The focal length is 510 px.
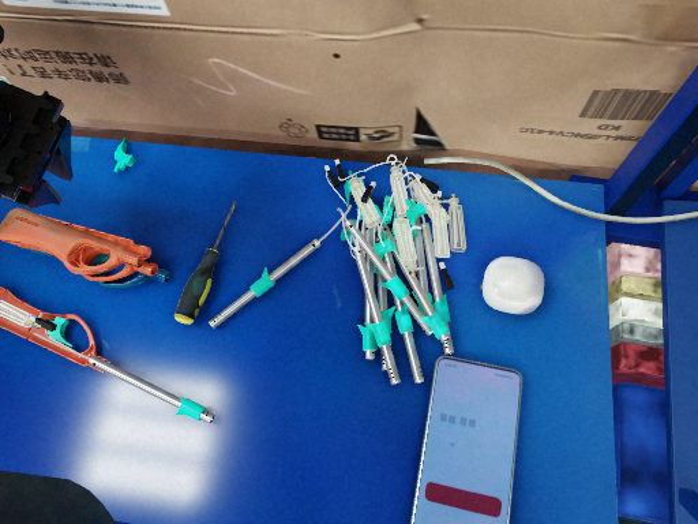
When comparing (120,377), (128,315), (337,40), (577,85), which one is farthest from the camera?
(128,315)

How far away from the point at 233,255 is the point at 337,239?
0.108m

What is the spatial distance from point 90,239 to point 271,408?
0.238 meters

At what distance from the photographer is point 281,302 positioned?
49.9 cm

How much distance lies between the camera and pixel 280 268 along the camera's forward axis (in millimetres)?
501

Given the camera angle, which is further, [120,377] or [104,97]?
[104,97]

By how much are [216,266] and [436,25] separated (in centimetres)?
30.4

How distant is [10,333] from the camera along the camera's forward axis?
50.4cm

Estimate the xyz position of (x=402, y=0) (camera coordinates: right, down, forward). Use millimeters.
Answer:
(39, -191, 370)

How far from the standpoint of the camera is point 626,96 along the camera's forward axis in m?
0.441

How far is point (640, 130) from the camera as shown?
1.574ft

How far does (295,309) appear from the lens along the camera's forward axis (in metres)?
0.495

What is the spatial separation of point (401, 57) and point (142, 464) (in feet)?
1.375

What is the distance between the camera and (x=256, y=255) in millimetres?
518

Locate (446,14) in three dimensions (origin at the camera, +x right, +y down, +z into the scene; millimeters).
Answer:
(74, -189, 387)

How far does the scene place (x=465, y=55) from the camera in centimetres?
42.6

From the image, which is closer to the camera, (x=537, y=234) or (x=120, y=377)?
(x=120, y=377)
